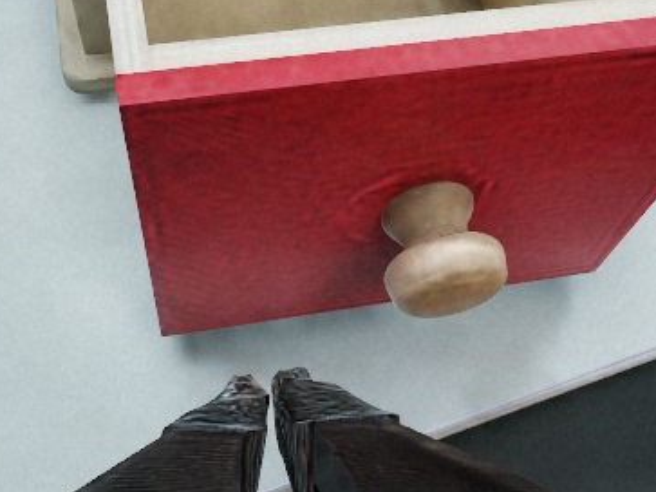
Q1. Point <579, 87> is how far from point <44, 485> in meters? Answer in a sentence.
A1. I get 0.144 metres.

Q2. What depth does the camera see point <581, 179> at in meters? Tell me briefly.
A2. Approximately 0.179 metres.

Q3. Measure how far point <271, 355> and point <331, 53> are from each other. [meters] Answer in a sentence.
A3. It's about 0.099 metres.

Q4. What distance is point <331, 53> from the camera at in meters? Tell me briefly.
A4. 0.136 metres from the camera.

